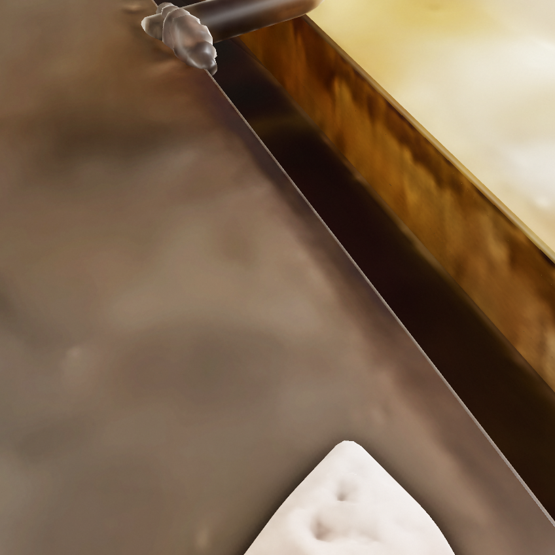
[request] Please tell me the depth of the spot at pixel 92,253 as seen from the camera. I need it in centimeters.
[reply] 15.6 cm
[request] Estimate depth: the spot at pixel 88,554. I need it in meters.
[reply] 0.112 m
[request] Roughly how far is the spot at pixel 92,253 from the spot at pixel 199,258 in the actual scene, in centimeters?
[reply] 2.4 cm
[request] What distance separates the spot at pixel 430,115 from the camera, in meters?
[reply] 0.228 m
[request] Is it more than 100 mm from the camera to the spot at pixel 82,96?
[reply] yes
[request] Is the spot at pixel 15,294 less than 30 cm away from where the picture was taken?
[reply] yes
